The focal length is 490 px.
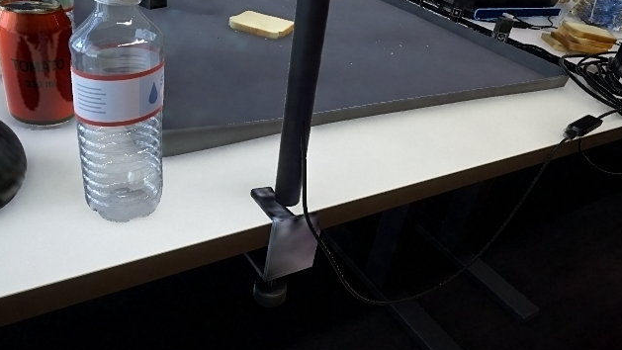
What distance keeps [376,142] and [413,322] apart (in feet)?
2.790

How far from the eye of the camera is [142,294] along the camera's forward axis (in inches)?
50.42

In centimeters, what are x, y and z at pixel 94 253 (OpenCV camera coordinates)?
(-16.8, 6.1, 37.9)

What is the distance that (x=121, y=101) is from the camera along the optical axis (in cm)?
34.1

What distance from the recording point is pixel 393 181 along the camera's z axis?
53.8cm

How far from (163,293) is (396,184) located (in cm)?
95.1

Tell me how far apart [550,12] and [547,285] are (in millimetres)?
849

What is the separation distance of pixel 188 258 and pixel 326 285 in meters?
1.043

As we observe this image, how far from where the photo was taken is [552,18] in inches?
55.46

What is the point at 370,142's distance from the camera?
60.5 centimetres

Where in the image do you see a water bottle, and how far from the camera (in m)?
(119, 103), 0.342 m

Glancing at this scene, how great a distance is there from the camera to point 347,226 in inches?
65.19

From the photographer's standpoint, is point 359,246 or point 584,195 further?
point 584,195

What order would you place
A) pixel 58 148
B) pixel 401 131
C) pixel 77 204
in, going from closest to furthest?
pixel 77 204
pixel 58 148
pixel 401 131

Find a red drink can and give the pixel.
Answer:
[45, 89]

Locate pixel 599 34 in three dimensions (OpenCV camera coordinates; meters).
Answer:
(0.659, -0.322, 1.099)

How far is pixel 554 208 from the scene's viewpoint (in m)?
1.978

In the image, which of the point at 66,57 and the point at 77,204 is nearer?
the point at 77,204

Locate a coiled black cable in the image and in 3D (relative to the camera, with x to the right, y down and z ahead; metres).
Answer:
[580, 128], at (0.404, -0.070, 0.723)

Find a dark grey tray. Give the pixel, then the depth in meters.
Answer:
[394,41], 0.981 meters

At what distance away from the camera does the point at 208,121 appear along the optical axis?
0.577 meters
